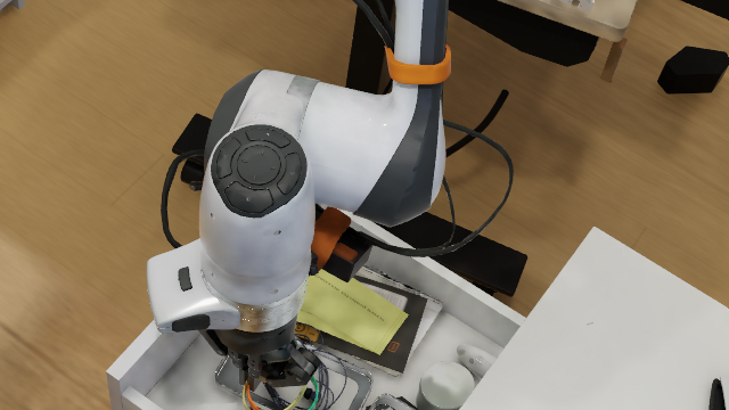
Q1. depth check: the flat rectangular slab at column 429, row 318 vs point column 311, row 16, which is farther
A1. My answer is point column 311, row 16.

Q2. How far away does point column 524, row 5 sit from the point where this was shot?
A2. Depth: 1.4m.

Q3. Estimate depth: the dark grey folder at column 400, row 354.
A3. Its depth is about 1.3m.

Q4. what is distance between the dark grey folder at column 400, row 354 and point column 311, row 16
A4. Around 1.2m.

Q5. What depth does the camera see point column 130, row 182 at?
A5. It's 2.1m away.

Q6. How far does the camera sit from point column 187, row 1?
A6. It's roughly 2.4m from the lens.

